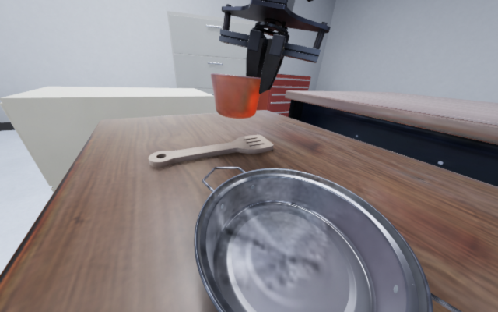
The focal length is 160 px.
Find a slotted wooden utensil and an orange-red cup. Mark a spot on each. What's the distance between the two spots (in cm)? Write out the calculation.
Slotted wooden utensil: pixel (253, 144), depth ~ 22.2 cm
Orange-red cup: pixel (239, 96), depth ~ 16.4 cm
Gap in the image plane ~ 4.7 cm
Depth gap = 22.2 - 16.4 = 5.8 cm
Distance = sqrt(gap in the image plane**2 + depth gap**2) = sqrt(4.7**2 + 5.8**2) = 7.5 cm
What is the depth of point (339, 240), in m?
0.106
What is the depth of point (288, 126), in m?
0.344
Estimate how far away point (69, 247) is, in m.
0.093
